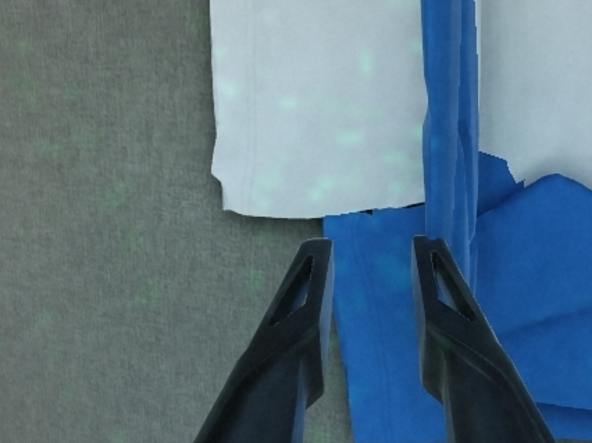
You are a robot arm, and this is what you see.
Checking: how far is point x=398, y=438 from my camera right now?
Around 21.1 cm.
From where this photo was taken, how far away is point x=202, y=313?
About 24.6 cm from the camera.
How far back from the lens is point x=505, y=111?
16.1 cm, roughly.
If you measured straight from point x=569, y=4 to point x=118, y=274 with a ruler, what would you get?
22.0 cm or so.
